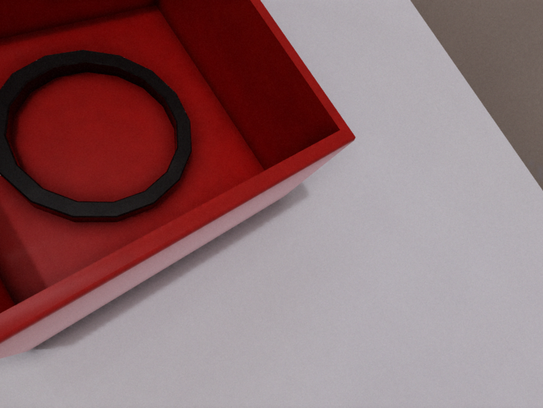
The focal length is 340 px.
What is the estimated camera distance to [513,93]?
198 mm

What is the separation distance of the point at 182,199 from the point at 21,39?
0.07 m

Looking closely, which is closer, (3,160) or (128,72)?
(3,160)

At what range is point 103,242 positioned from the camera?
9.6 cm

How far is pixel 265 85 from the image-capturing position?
10.3 centimetres

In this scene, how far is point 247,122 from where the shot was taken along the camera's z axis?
0.390ft

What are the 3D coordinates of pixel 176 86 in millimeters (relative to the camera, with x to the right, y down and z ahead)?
(-34, -42, 122)

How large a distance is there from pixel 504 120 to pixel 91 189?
0.721 ft

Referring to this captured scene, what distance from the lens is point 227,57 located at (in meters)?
0.11

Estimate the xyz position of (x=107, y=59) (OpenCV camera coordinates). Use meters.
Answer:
(-0.053, -0.047, 0.108)

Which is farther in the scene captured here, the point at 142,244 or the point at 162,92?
the point at 162,92

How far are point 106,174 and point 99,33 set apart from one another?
0.174ft

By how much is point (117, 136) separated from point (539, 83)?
208 mm

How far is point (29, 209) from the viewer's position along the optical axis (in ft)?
0.30

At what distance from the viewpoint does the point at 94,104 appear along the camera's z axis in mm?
108

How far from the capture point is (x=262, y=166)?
12.5 cm

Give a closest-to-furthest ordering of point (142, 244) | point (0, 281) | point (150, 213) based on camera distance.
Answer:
1. point (142, 244)
2. point (0, 281)
3. point (150, 213)
